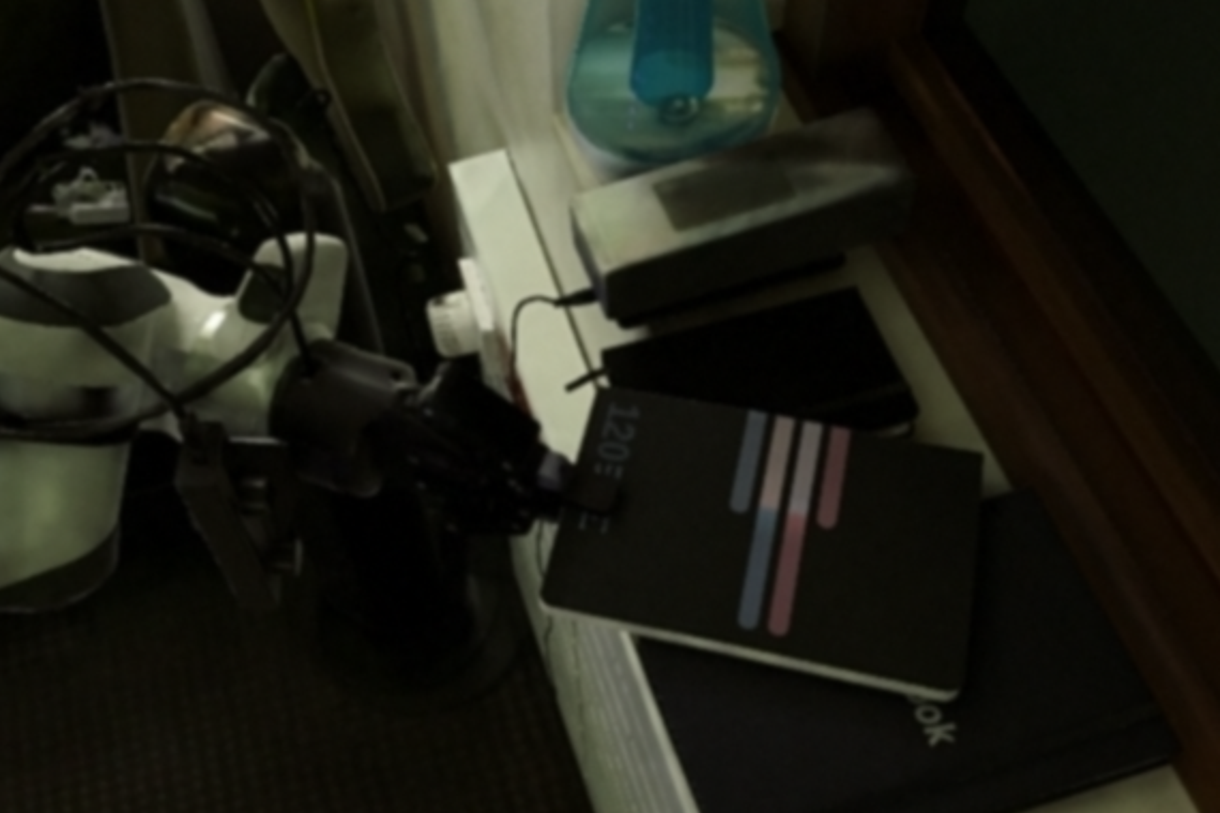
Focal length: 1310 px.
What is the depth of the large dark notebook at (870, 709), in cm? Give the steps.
True size: about 21.1 cm
Endpoints: (685, 780), (1110, 618)
Apparent size = sqrt((1110 - 685)^2 + (780 - 618)^2) = 455 px
Distance from the camera = focal length * true size / apparent size = 1310 * 21.1 / 455 = 60.7 cm
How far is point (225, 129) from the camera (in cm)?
111.8
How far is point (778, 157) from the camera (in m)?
0.71
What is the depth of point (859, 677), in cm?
58.9
